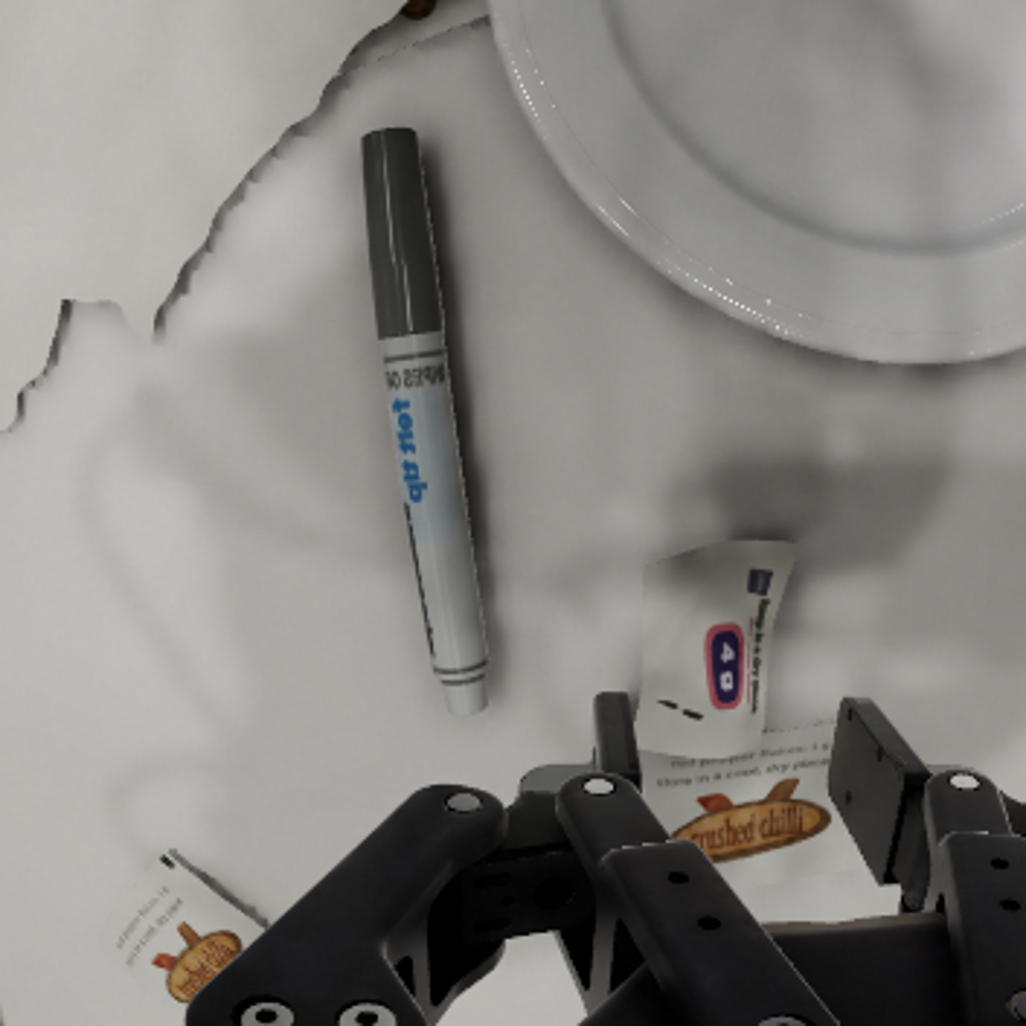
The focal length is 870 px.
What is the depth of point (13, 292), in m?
0.186
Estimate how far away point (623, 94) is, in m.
0.178
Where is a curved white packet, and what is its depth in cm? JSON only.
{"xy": [693, 713], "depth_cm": 19.8}
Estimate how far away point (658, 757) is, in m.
0.212
